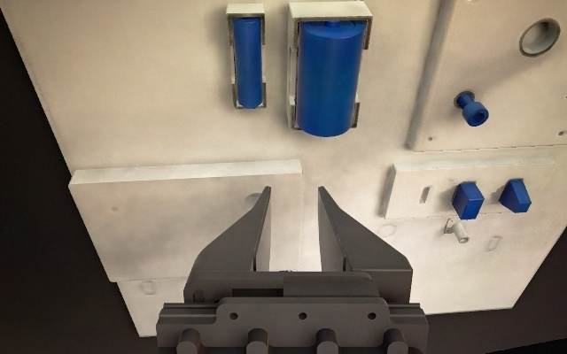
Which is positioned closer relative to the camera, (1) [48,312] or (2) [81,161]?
(2) [81,161]

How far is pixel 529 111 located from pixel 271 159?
167 mm

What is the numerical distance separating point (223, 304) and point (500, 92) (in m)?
0.22

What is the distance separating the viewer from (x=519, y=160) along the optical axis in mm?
303

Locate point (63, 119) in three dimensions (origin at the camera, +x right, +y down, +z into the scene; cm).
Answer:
(-13.1, -3.4, 25.3)

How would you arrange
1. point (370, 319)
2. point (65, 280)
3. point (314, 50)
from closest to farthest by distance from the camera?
point (370, 319) < point (314, 50) < point (65, 280)

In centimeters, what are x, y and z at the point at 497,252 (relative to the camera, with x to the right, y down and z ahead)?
(19.1, 6.8, 38.2)

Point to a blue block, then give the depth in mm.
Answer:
(514, 190), 304 mm

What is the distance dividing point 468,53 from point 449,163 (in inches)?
3.42

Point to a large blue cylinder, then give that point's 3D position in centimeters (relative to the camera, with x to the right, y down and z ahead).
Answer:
[335,42], at (2.4, -6.3, 20.2)

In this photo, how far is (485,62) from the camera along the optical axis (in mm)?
243

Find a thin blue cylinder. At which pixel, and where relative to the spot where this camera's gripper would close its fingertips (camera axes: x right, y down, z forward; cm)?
(248, 34), offset (-2.3, -8.2, -0.1)

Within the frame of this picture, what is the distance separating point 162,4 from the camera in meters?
0.21

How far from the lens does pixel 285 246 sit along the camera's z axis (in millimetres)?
328

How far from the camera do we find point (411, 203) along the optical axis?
0.32m

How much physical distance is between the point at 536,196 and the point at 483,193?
45mm

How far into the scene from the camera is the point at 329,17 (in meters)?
0.21

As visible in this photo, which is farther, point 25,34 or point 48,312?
point 48,312

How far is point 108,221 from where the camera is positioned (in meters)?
0.29

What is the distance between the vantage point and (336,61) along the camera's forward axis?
20.8cm
